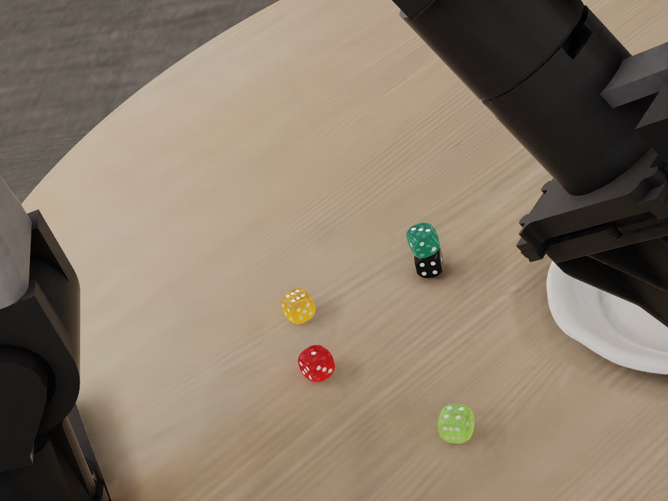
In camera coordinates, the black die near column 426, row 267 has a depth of 0.90 m.
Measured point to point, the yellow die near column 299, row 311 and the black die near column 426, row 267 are 0.07 m apart.
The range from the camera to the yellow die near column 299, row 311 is 0.89 m.
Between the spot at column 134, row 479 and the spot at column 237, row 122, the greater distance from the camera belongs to the spot at column 237, row 122.
